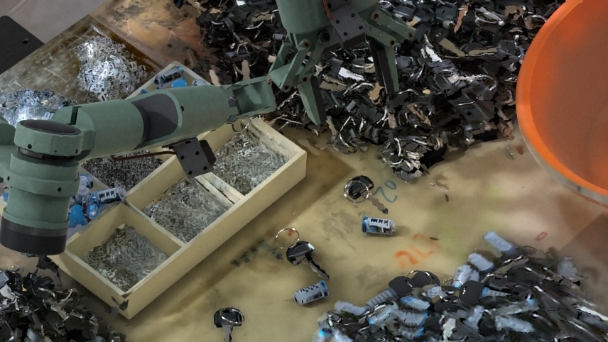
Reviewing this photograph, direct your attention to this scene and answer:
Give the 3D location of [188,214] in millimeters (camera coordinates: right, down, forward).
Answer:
(-113, 43, 2704)

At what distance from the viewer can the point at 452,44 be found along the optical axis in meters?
2.791

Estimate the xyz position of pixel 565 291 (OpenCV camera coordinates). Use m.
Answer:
(0.244, 0.113, 2.584)

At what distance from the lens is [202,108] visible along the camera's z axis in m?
2.415

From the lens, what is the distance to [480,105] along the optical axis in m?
2.742

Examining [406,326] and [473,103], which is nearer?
[406,326]

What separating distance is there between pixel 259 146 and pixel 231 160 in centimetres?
3.5

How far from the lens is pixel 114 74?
2.836m

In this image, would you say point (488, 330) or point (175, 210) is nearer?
point (488, 330)

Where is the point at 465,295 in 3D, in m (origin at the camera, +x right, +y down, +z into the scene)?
(0.151, 0.116, 2.577)

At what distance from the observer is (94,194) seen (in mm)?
2685

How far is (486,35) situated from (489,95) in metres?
0.088

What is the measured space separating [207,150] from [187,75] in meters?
0.321

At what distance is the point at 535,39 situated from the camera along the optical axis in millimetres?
2698

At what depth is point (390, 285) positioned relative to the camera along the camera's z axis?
262.8 cm

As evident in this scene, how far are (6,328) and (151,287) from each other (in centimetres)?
14.5

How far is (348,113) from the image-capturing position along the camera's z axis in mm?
2772

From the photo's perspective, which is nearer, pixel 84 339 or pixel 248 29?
pixel 84 339

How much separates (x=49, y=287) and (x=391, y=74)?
0.387 metres

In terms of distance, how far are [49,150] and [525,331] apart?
20.66 inches

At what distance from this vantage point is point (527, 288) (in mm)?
2575
